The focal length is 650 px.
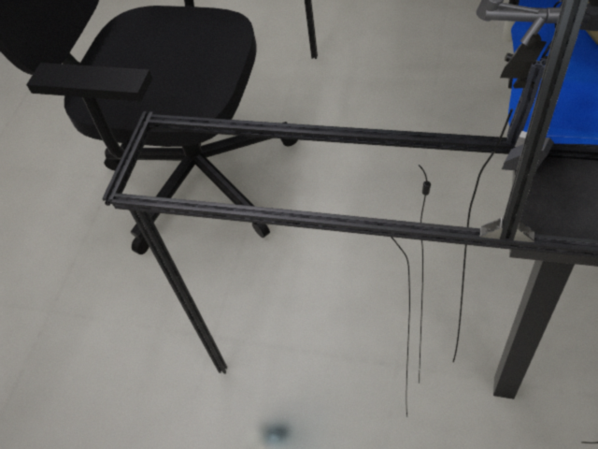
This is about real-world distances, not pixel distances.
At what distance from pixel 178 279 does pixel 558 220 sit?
73.5 centimetres

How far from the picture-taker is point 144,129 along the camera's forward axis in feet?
3.884

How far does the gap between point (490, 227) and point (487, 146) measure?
17.0cm

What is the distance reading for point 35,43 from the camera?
5.015 feet

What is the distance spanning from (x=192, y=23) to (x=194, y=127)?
0.725 m

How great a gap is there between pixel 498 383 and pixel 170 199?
91.0 centimetres

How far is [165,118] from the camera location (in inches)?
47.08

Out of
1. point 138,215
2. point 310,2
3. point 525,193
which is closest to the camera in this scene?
point 525,193

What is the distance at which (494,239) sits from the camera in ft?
3.168

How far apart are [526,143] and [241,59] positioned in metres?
1.040

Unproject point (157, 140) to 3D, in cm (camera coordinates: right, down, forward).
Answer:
(-34.9, -20.6, 159.2)

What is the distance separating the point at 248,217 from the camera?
1.048 m

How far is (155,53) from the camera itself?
1.734 m

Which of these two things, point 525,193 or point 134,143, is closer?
point 525,193

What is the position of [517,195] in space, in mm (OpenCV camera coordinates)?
(296, -39, 876)

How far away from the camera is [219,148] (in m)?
2.006

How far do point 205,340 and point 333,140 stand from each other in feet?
2.166

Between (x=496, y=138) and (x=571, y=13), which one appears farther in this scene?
(x=496, y=138)

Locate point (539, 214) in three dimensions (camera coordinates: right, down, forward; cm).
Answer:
(37.5, -1.5, 100.6)

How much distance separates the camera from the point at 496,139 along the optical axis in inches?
42.39

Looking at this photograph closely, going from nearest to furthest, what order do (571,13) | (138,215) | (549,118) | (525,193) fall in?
(571,13)
(549,118)
(525,193)
(138,215)

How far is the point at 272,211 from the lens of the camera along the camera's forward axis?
3.425 ft

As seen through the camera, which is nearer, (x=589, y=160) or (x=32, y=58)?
(x=589, y=160)
